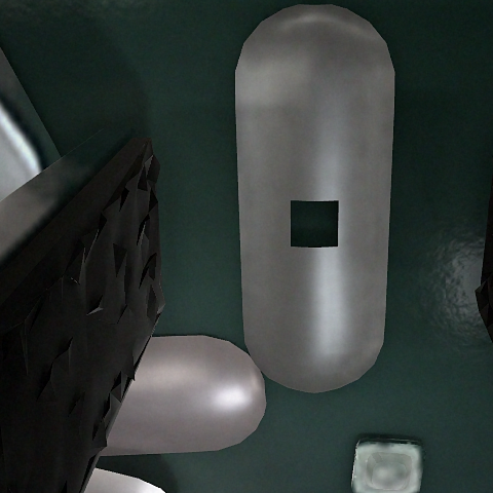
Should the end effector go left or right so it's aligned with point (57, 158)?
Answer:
That's left.
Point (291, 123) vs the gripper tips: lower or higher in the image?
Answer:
Point (291, 123) is higher in the image.
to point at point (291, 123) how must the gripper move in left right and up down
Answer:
4 millimetres to the left and 11 millimetres up in the tool frame.
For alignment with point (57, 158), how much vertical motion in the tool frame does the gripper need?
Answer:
Moving 6 millimetres up aligns it.
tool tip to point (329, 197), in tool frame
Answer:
1 millimetre to the right, 2 millimetres up and 6 millimetres forward to get there.
